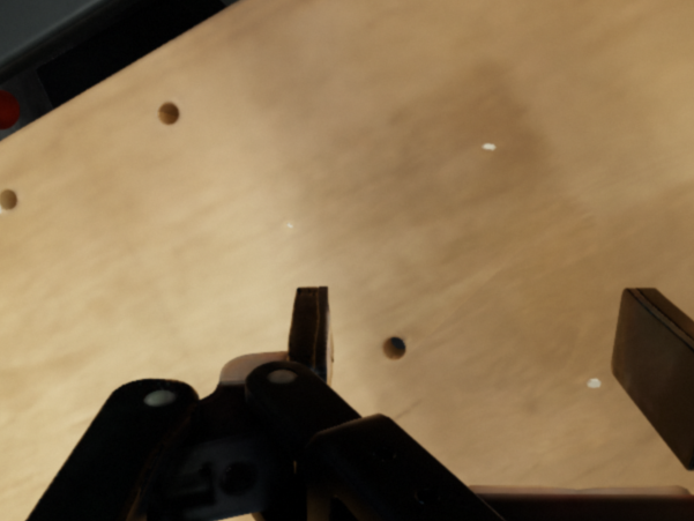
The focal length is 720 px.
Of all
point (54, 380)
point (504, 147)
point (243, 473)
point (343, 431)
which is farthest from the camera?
point (54, 380)

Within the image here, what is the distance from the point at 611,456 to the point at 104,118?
0.244 metres

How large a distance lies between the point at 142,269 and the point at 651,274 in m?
0.202

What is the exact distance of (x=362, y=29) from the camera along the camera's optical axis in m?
0.283

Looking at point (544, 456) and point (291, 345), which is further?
point (544, 456)

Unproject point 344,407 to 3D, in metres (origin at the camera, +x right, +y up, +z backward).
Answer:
(0.000, -0.022, -0.106)

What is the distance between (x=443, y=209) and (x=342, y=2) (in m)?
0.091

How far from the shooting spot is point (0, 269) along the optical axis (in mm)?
308

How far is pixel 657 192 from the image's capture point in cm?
27.3

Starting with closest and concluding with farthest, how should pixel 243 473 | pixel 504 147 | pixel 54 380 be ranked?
pixel 243 473, pixel 504 147, pixel 54 380

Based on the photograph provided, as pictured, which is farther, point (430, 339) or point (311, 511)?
point (430, 339)

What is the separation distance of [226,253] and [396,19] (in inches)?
4.52

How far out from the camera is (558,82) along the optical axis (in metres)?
0.275

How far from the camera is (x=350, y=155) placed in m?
0.286

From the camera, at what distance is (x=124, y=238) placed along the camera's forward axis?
0.300 m

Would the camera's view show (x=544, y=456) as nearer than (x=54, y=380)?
Yes

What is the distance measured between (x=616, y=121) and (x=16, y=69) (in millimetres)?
256

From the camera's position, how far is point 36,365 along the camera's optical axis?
0.309 metres

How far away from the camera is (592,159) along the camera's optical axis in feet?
0.902

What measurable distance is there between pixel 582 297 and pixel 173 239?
16.5 cm

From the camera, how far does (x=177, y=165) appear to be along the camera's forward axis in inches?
11.63

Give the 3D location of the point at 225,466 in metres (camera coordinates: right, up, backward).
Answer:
(-0.019, -0.031, -0.110)

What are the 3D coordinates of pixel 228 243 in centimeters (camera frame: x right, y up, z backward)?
(-4.9, 0.7, -29.5)
